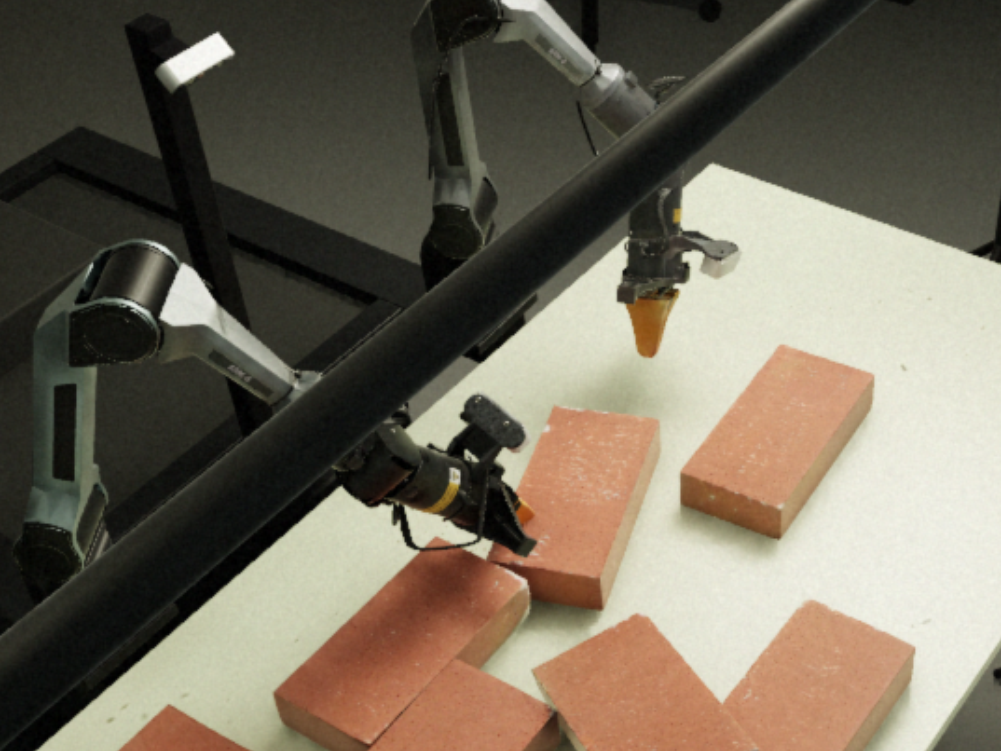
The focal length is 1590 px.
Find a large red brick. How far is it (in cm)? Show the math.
Pixel: (379, 643)
Edge pixels: (312, 741), (496, 564)
Size in pixels = √((496 − 312)² + (741 − 564)²) = 255 px
Real size ≈ 24.6 cm
Distance from the camera = focal length × real size / size in pixels = 1590 × 24.6 / 255 = 153.4 cm
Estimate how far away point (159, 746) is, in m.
1.430
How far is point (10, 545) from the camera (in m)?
1.675
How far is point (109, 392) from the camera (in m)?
1.878
